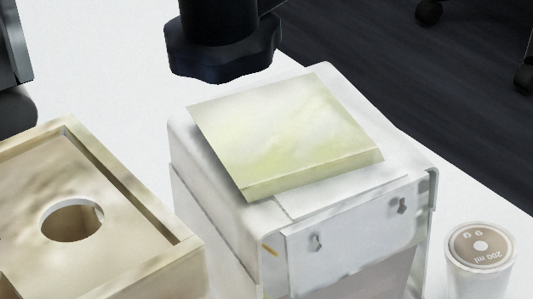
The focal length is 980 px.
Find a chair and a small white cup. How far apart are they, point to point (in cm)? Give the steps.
Chair: pixel (524, 75), depth ≈ 201.2 cm
Small white cup: pixel (488, 258), depth ≈ 60.7 cm
Difference across the image ≈ 46.5 cm
Depth difference = 201.2 - 60.7 = 140.5 cm
Total distance = sqrt(difference across the image^2 + depth difference^2) = sqrt(46.5^2 + 140.5^2) = 148.0 cm
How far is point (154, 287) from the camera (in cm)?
48.9
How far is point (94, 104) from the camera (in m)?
0.820
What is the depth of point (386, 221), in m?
0.536
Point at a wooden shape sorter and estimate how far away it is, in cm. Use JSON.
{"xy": [48, 182], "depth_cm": 54.1}
